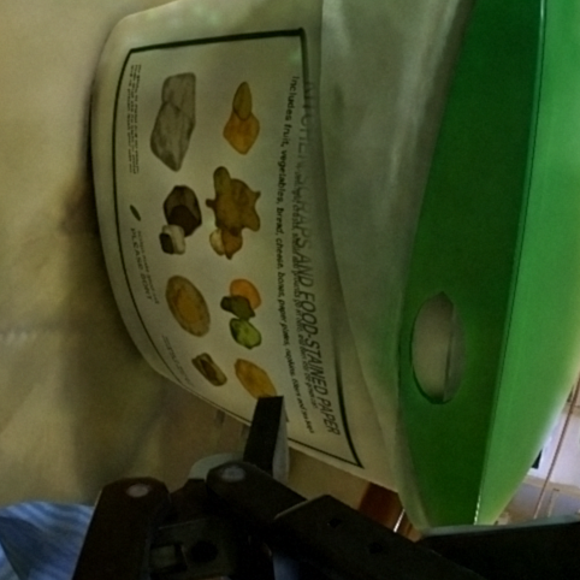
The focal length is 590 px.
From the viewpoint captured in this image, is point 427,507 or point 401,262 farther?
point 427,507

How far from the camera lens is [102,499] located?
0.103m

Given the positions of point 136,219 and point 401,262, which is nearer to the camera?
point 401,262

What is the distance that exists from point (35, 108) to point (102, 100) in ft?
0.111

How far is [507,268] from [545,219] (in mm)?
21

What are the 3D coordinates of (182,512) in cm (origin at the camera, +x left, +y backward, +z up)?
(2.2, -10.8, -4.3)

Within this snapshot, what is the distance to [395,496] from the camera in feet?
1.254

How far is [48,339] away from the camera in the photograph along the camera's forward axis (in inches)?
11.06

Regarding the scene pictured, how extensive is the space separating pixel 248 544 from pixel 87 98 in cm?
23.8

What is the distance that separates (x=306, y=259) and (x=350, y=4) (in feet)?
0.304

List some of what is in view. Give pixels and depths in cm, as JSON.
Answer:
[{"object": "white container", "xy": [353, 211], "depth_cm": 18.9}]

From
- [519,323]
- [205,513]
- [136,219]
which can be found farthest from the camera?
[136,219]

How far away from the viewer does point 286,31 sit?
20.5cm

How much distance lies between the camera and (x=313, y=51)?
198 millimetres

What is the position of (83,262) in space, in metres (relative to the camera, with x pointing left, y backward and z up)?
(0.107, -0.293, 0.015)

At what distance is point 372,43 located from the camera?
17.1 cm

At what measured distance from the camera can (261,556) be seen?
0.367 ft

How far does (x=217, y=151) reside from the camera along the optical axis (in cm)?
22.9
